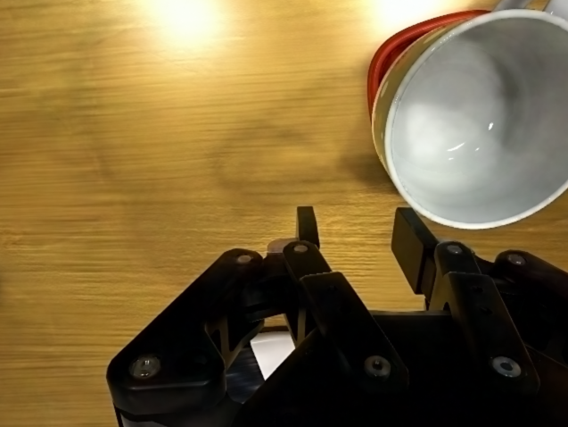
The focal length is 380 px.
Distance of the mug at x=496, y=134 from the lens (meters)? Digits only. -> 0.282
depth of the point at x=416, y=339
(Unit: meters) Digits only. -> 0.089
What's the camera's distance to the point at x=96, y=64 (meters)? Digits only. -> 0.296
Checking: how far is the point at x=383, y=273 from the point at x=399, y=414 (meters)? Digits only. -> 0.298
Compared with the point at x=127, y=160, is the point at x=521, y=194 closer to the camera? True or false? -> true
